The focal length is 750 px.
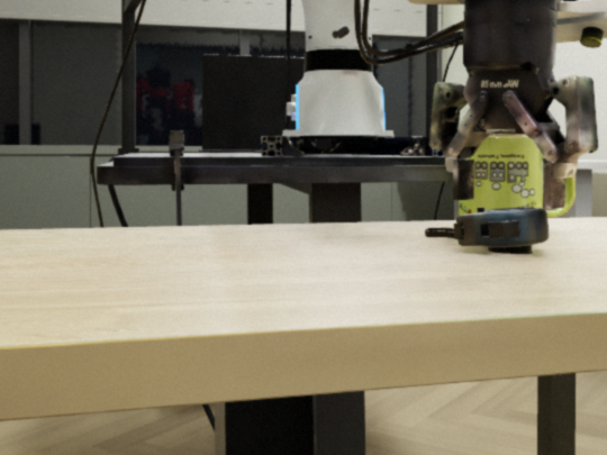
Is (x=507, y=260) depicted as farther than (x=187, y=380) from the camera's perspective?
Yes

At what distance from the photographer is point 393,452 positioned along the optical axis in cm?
194.0

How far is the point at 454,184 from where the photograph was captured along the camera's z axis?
63.7 cm

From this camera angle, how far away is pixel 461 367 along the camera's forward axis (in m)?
0.357

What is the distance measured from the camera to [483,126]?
0.609m

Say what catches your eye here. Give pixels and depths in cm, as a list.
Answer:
- dark blue tape measure (483,229): 58.8 cm

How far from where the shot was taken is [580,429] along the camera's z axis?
2046 mm

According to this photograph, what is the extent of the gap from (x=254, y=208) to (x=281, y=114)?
20.51 inches

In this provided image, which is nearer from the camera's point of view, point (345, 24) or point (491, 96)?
point (491, 96)

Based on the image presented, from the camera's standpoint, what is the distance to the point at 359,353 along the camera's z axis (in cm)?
34.8

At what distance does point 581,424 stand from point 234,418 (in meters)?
1.271

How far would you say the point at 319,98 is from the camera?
1.176 metres

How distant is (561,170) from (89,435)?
1.844 m

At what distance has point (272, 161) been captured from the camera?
41.52 inches

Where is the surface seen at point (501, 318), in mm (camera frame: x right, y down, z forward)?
(96, 44, 359)

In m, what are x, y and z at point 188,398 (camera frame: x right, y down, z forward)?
(-0.049, 0.073, 0.336)

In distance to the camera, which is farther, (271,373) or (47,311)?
(47,311)

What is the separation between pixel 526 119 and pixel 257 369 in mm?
330
